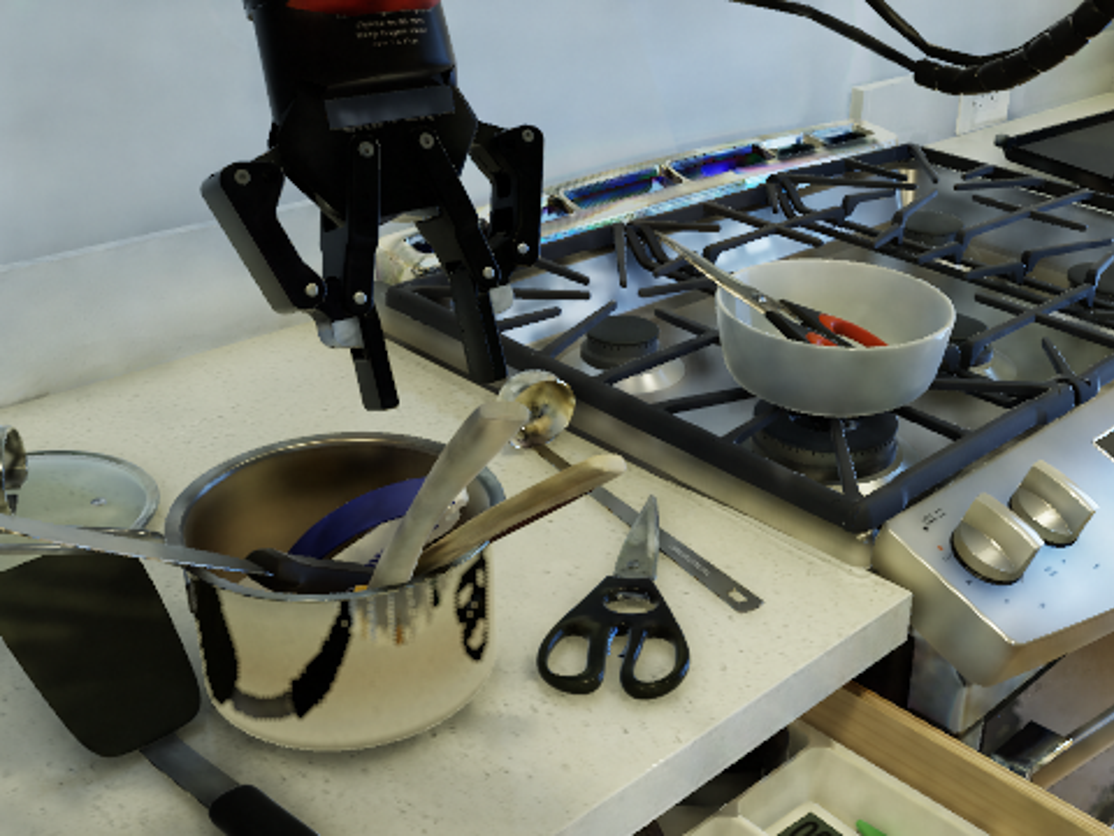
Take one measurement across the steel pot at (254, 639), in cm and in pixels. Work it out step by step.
Actual size ≈ 14.9 cm
Edge pixels: (201, 659), (496, 640)
Apparent size = sqrt((496 - 201)^2 + (659 - 640)^2) = 296 px
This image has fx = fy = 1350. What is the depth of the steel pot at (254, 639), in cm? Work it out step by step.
Distance = focal length * actual size / apparent size = 1350 * 14.9 / 296 = 68.0 cm
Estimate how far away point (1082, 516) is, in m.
0.893
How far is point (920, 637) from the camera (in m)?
0.875
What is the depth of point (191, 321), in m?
1.111
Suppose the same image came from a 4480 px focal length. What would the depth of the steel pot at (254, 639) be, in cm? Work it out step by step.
Distance = focal length * actual size / apparent size = 4480 * 14.9 / 296 = 225.5 cm
